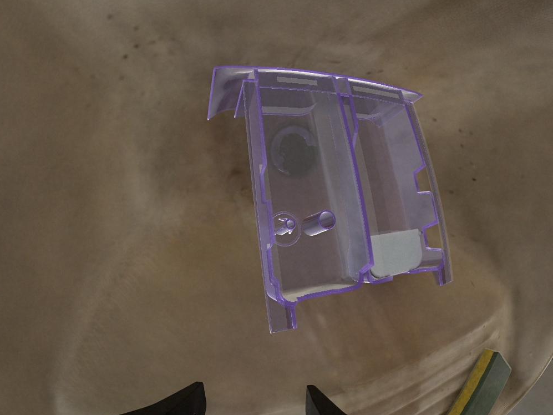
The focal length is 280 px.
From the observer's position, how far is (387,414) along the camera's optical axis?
0.604ft

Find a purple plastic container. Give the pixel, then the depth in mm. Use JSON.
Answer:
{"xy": [307, 175], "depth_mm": 258}

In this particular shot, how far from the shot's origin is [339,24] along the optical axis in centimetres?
17.7

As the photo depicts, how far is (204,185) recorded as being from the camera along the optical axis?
300mm

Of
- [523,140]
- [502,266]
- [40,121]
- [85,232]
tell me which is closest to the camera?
[40,121]

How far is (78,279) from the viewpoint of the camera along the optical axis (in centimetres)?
17.5

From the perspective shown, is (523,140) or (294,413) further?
(523,140)

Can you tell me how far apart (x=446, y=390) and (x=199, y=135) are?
38.6cm

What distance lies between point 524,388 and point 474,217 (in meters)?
0.265

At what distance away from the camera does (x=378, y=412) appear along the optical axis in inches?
7.03

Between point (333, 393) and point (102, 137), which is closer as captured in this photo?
point (333, 393)

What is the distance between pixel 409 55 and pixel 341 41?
71 millimetres

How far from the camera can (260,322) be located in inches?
8.11

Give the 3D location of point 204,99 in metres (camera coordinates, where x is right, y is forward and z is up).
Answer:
(-0.077, 0.273, 0.115)

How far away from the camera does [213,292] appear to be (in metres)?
0.226

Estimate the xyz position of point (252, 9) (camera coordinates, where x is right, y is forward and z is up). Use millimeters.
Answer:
(-17, 159, 139)

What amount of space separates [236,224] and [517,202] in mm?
337

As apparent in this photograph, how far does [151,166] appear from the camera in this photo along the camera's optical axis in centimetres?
27.0
